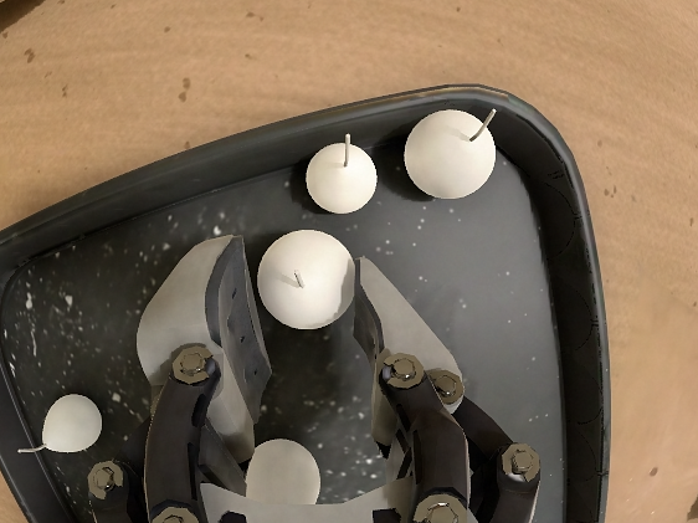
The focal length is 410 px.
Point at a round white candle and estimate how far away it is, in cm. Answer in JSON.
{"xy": [317, 263], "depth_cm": 11.1}
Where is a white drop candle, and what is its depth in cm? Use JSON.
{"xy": [80, 419], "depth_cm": 14.1}
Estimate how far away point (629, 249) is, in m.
0.159
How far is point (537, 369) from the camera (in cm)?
16.1
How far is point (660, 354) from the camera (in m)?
0.165
